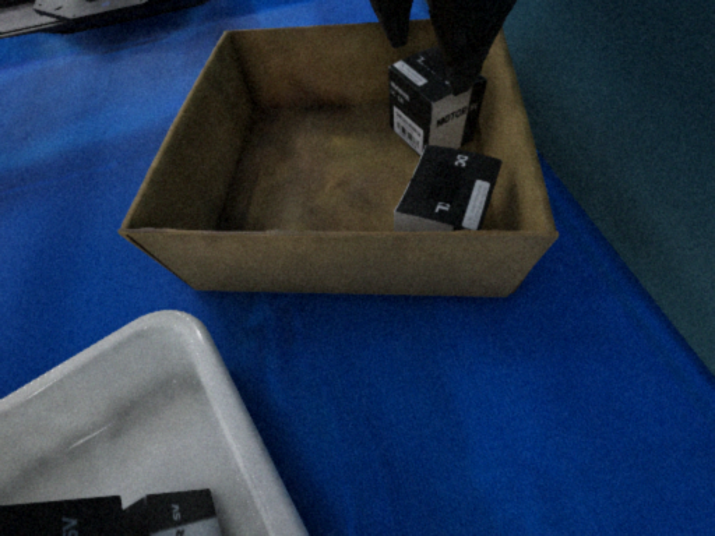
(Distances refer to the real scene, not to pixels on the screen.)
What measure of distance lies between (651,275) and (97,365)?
31.2 centimetres

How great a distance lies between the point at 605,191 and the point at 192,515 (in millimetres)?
293

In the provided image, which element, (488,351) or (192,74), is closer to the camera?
(488,351)

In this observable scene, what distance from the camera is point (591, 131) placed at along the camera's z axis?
235mm

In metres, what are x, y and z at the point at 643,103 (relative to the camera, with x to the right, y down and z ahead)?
(0.172, -0.099, 0.207)

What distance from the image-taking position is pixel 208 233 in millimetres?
177

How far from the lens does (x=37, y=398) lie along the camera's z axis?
0.571 feet

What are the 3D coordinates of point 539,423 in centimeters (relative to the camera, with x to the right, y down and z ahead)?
(9.7, 8.3, 18.3)

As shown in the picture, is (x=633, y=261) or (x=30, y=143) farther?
(x=30, y=143)

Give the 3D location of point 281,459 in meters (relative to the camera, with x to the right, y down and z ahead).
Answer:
(-0.041, 0.104, 0.185)

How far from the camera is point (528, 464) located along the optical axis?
0.174 metres

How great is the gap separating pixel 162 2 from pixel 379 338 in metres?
0.538

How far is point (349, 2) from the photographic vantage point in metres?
0.448

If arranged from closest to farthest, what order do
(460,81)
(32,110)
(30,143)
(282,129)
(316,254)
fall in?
(316,254) → (460,81) → (282,129) → (30,143) → (32,110)

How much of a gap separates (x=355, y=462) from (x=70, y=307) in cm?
22.8

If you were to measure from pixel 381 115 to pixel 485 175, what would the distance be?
0.159 m

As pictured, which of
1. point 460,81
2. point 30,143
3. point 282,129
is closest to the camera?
point 460,81

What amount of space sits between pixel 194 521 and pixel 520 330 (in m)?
0.195

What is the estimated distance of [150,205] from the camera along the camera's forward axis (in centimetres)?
20.0

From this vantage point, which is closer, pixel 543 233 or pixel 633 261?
pixel 543 233

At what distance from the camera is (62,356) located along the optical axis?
0.228 m

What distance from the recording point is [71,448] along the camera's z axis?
194 millimetres

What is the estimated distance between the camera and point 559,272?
0.742 ft
